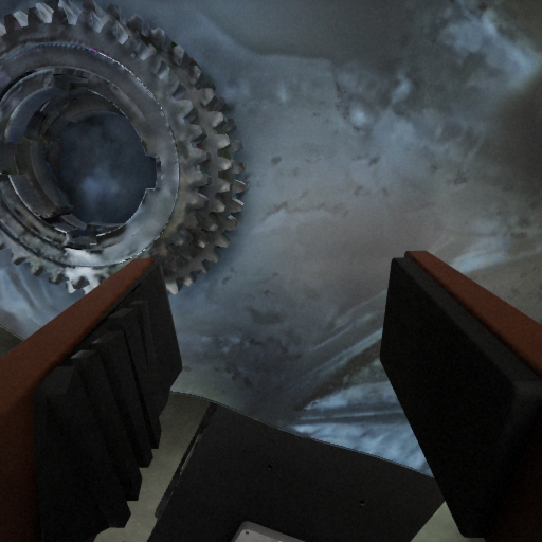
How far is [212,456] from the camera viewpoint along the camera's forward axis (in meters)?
0.566

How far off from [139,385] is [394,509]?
0.747m

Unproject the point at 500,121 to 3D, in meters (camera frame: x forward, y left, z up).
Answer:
(0.123, -0.090, 0.059)

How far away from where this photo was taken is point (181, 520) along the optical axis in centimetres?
61.0

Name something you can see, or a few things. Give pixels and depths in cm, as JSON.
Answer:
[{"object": "metal gear", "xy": [156, 114], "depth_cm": 9.7}]

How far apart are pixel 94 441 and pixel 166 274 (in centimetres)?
9.6

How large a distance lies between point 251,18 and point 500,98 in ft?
0.326

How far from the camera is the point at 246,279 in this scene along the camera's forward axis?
0.143 metres

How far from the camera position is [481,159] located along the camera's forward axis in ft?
0.418

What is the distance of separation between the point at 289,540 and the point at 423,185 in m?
0.740

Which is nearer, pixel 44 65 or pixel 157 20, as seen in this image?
pixel 44 65

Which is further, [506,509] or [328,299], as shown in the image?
[328,299]

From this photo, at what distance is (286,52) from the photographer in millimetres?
118

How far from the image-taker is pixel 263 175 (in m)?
0.130

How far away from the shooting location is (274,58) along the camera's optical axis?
0.388 ft

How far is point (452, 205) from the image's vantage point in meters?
0.133

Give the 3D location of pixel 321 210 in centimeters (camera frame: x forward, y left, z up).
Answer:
(13.4, -2.1, 2.6)

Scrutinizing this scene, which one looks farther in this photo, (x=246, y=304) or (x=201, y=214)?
(x=246, y=304)
